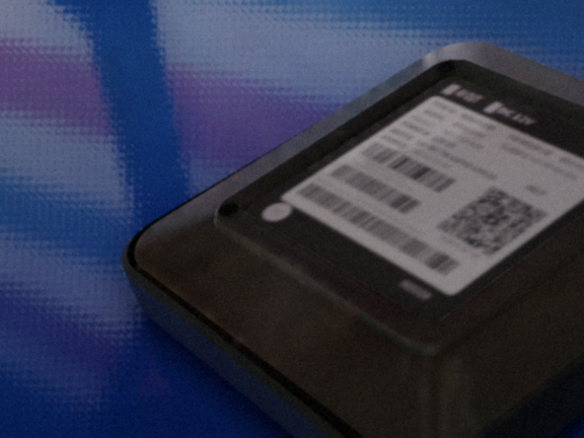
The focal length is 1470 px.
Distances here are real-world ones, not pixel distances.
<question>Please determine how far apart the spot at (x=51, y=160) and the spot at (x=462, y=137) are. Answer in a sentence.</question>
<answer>The vector from the spot at (x=51, y=160) to the spot at (x=462, y=137) has a length of 5.3in.</answer>
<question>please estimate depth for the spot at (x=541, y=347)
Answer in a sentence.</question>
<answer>The camera sees the spot at (x=541, y=347) at a depth of 11.0in.</answer>
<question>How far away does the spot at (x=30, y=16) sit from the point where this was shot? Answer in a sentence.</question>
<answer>Relative to the camera, the spot at (x=30, y=16) sits at a depth of 19.5in.</answer>
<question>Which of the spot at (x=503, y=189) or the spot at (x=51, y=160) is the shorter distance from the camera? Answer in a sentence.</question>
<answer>Weighing the spot at (x=503, y=189) against the spot at (x=51, y=160) for camera distance, the nearer is the spot at (x=503, y=189).</answer>
